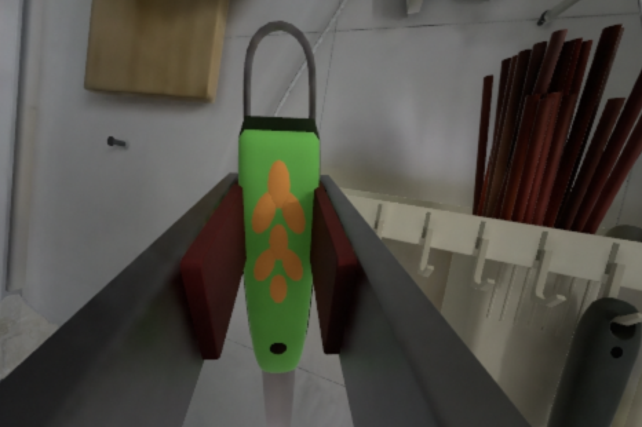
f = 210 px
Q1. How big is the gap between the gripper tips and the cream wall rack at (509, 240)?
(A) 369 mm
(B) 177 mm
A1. B

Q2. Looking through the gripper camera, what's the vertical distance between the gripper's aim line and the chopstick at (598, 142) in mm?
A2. 12 mm up

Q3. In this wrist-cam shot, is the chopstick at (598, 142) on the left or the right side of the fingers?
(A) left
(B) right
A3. B

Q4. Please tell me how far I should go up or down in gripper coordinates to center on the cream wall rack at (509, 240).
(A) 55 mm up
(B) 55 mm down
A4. B

